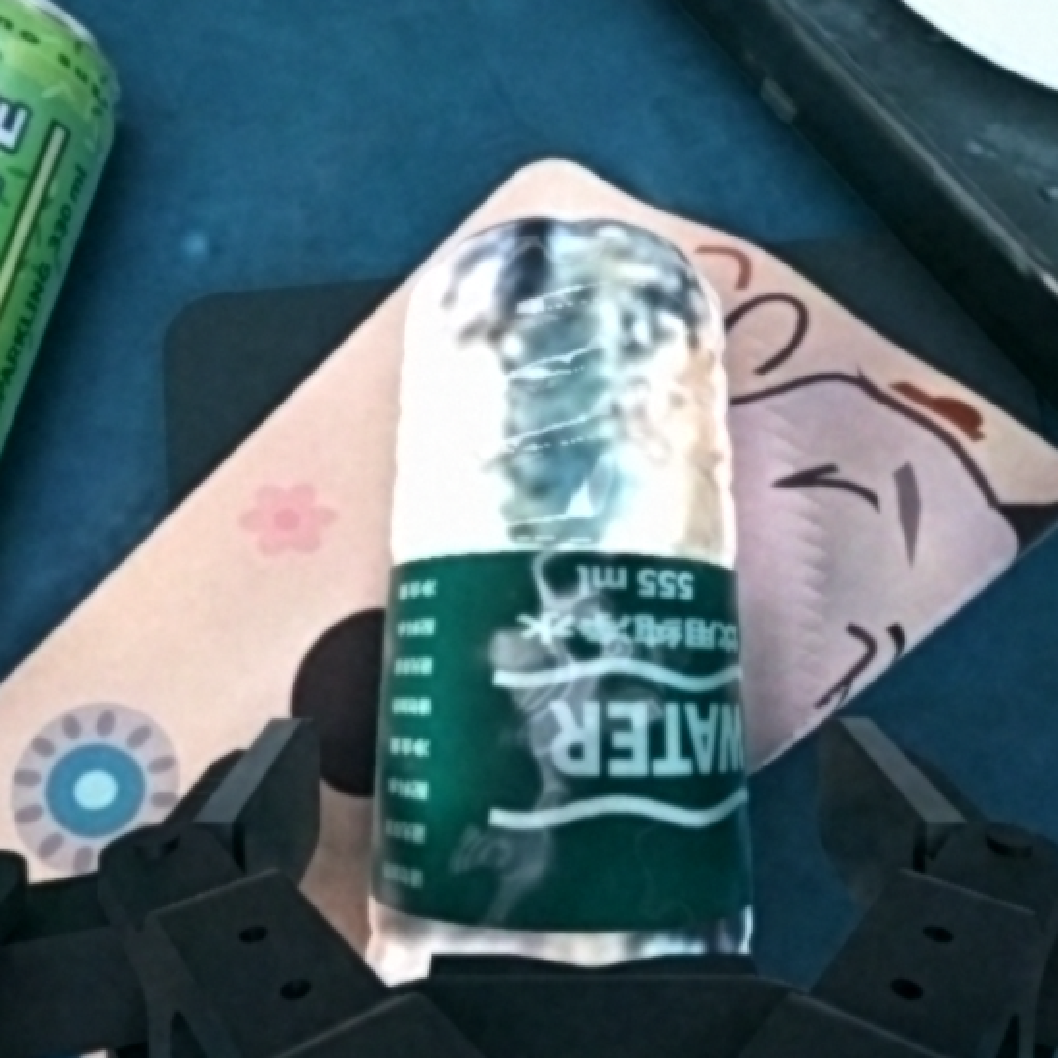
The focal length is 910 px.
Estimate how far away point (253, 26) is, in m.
0.247
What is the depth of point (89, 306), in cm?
22.5
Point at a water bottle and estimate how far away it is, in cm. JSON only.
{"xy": [578, 597], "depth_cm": 13.9}
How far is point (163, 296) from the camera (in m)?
0.225
